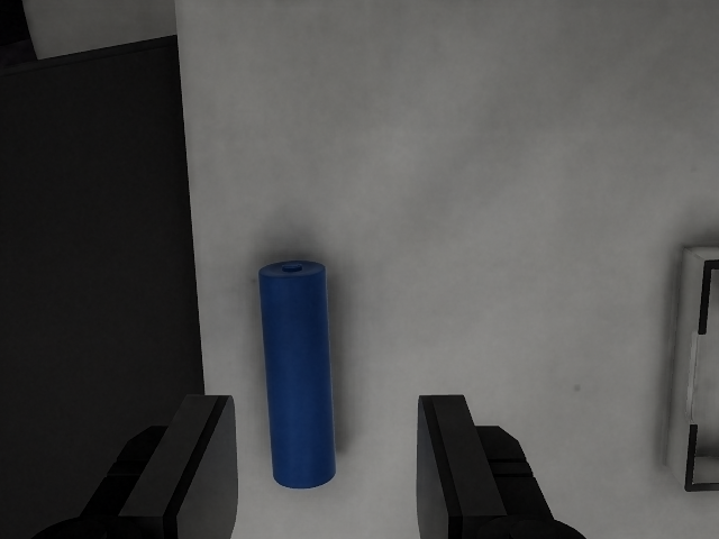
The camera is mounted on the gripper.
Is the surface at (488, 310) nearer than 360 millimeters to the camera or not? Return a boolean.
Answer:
true
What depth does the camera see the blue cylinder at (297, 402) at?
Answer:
175 millimeters
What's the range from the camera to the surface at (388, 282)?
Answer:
184 millimeters
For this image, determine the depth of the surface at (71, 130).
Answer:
181 millimeters
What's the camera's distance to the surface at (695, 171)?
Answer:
179 millimeters
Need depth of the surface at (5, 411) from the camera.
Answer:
198 millimeters
